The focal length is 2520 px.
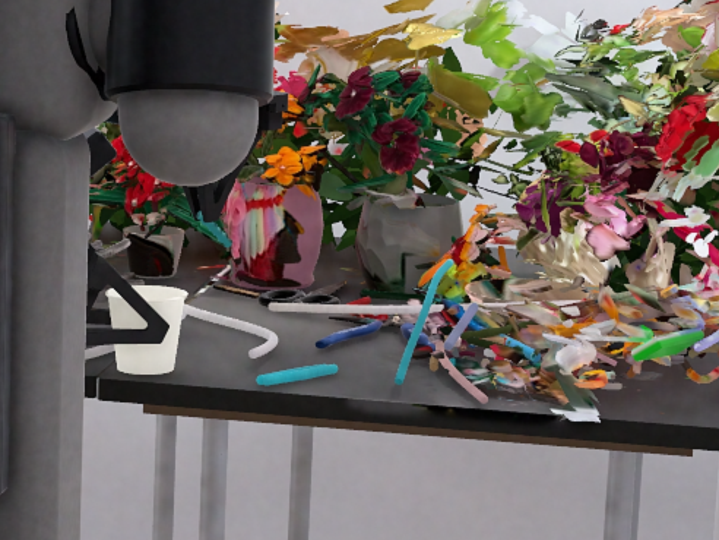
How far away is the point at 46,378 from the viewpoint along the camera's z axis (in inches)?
56.98

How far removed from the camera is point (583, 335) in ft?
5.60

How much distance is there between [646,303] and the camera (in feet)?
5.70

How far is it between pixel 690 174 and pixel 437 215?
0.33 metres

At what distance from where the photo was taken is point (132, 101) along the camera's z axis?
4.599 feet

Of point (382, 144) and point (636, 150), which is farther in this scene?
point (382, 144)

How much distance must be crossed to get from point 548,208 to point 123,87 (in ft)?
2.12

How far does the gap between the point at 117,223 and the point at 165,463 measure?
239 millimetres

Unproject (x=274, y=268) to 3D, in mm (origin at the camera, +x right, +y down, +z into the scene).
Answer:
(-71, -1, 2088)

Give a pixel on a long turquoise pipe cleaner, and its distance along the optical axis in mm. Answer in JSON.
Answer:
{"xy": [437, 274], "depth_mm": 1936}

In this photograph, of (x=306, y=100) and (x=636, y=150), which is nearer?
(x=636, y=150)

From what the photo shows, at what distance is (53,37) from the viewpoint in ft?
4.64

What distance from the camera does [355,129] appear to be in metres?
2.06

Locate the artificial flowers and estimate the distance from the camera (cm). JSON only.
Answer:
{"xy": [710, 192], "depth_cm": 196.2}

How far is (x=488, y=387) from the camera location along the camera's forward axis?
174.7 centimetres

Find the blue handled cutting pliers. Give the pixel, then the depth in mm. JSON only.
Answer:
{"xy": [332, 338], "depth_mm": 1882}

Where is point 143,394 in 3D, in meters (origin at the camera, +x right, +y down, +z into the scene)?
(-0.150, 0.087, 1.751)

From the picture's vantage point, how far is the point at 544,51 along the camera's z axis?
2179 millimetres

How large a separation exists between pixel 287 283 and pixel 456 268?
0.17 metres

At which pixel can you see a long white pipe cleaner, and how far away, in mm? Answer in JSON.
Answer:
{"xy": [290, 309], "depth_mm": 1998}

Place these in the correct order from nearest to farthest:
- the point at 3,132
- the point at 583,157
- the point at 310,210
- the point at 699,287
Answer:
the point at 3,132 < the point at 699,287 < the point at 583,157 < the point at 310,210
